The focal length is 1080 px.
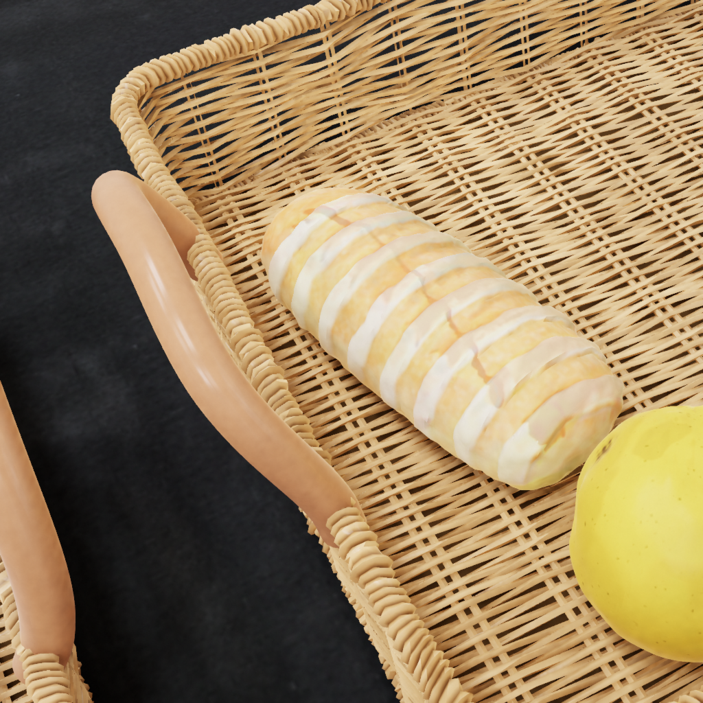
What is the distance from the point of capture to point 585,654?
29.7cm

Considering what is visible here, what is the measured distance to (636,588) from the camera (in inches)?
9.95

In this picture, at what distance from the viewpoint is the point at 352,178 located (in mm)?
429

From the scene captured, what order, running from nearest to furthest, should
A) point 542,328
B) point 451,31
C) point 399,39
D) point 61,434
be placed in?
point 542,328 → point 61,434 → point 399,39 → point 451,31

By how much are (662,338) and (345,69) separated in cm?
16.1

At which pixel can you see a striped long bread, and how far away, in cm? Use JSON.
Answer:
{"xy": [461, 323], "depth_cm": 32.0}

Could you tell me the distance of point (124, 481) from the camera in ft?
1.172

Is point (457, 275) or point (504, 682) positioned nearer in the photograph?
point (504, 682)

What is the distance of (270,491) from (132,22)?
28.3 centimetres

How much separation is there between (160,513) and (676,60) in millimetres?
287

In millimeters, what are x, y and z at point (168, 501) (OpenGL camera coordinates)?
(-60, -49, -351)

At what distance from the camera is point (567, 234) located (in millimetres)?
400

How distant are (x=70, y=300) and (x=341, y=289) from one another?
127mm

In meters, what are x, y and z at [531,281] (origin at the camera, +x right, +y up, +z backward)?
(0.065, 0.025, -0.391)

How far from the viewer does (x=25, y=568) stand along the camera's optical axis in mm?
230

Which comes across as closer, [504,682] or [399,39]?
[504,682]

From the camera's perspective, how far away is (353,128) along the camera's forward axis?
460 mm

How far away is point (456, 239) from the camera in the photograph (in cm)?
35.6
